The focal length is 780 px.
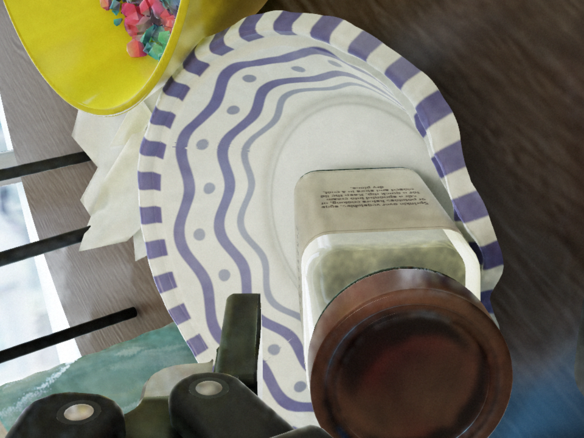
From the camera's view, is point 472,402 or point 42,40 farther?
point 42,40

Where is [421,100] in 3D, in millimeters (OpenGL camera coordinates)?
(34, 31, -207)

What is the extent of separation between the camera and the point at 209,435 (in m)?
0.106

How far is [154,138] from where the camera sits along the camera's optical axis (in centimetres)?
27.9

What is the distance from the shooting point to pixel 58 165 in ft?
1.498

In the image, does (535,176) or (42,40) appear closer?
(535,176)

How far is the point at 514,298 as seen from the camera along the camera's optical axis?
0.245m

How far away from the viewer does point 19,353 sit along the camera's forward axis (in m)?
0.428

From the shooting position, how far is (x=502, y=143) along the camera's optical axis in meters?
0.235

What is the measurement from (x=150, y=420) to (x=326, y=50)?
0.139m

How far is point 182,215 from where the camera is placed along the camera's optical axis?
0.970ft

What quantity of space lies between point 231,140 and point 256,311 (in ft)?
0.481

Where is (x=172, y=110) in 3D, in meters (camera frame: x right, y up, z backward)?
(-0.042, 0.038, -0.273)

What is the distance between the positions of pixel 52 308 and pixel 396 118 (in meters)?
0.958

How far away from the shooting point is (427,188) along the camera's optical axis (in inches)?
9.26

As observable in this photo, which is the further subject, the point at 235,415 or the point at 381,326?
the point at 381,326
